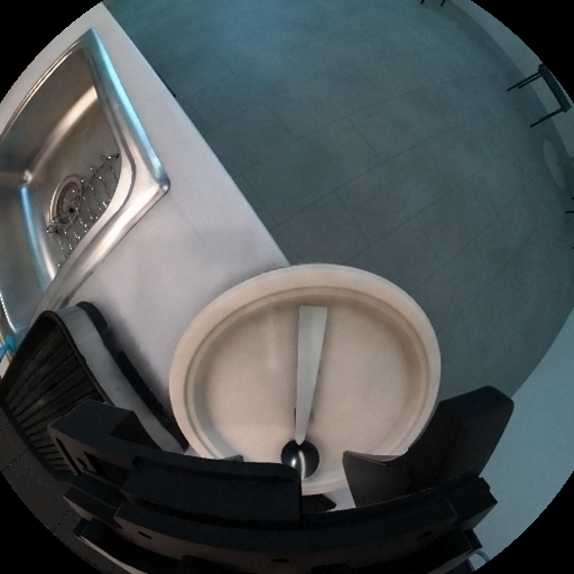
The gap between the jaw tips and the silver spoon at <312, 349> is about 7.9 centimeters.
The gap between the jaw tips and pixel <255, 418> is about 5.8 centimeters.
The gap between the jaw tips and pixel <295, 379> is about 6.2 centimeters.
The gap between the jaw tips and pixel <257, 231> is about 16.4 centimeters.
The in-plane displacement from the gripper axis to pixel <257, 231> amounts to 2.7 centimeters to the left and 14.5 centimeters up.
